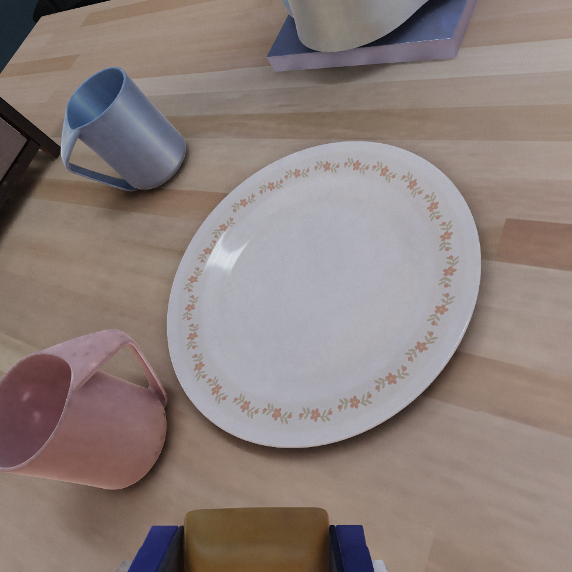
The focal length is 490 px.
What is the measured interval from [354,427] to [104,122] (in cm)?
35.6

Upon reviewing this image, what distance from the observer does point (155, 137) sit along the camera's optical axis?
19.61 inches

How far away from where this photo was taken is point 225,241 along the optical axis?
43.6 cm

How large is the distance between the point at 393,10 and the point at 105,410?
40.0 cm

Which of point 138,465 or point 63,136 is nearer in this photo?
point 138,465

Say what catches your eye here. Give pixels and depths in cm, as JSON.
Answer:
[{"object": "white plate", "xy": [263, 338], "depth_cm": 38.2}, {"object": "pink cup", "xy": [40, 411], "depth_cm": 37.1}, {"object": "blue cup", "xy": [127, 121], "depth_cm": 46.9}]

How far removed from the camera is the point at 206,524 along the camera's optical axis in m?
0.171

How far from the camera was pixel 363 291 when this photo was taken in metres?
0.361

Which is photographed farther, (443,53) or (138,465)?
(443,53)

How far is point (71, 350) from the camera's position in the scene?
1.110 feet

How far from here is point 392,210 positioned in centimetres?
37.8

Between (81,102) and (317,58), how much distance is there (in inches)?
9.74

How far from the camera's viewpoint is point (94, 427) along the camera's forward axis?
1.058 feet

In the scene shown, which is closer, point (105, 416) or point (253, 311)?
point (105, 416)

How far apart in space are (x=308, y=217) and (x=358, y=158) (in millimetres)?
64

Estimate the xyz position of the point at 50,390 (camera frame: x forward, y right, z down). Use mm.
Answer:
(373, -179, 79)

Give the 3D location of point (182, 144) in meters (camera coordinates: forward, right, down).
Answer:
(0.534, -0.113, -0.154)

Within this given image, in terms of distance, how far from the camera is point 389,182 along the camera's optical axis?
1.257 ft
